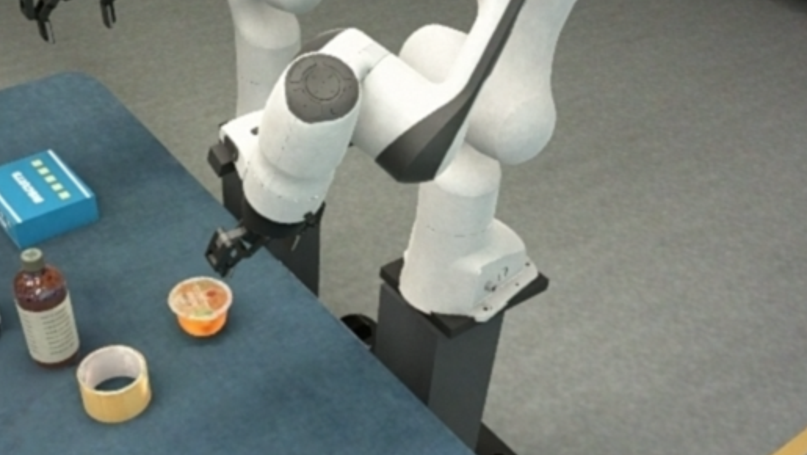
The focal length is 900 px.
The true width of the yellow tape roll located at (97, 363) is 0.08 m.
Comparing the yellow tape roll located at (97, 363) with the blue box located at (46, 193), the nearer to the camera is the yellow tape roll.
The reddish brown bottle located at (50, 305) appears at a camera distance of 1.16 m.
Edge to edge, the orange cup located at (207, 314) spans 0.08 m.
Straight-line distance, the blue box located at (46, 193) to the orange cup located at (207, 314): 0.40 m.
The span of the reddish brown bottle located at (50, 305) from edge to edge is 0.06 m.
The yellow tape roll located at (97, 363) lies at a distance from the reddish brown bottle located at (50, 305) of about 0.10 m.
